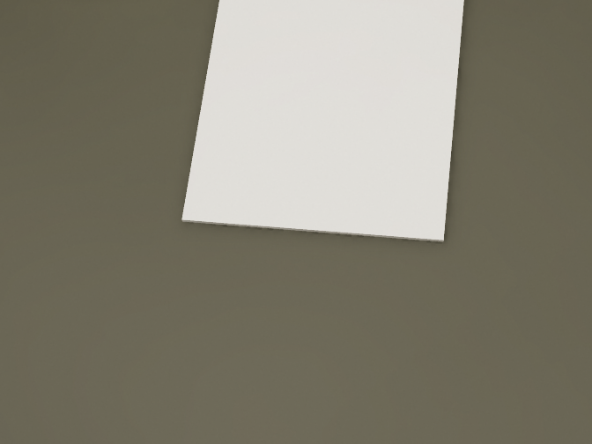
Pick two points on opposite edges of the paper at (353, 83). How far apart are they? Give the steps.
Actual size: about 14.0 cm
Opposite edges: (207, 71), (456, 92)
Size in the image = sqrt((456 - 207)^2 + (92 - 71)^2) = 250 px
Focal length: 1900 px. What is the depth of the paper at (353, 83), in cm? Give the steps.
Depth = focal length * actual size / size in the image = 1900 * 14.0 / 250 = 106.4 cm
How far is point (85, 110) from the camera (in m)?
1.057
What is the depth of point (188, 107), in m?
1.056
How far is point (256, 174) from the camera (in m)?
1.028
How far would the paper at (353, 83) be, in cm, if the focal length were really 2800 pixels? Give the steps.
Depth = focal length * actual size / size in the image = 2800 * 14.0 / 250 = 156.8 cm
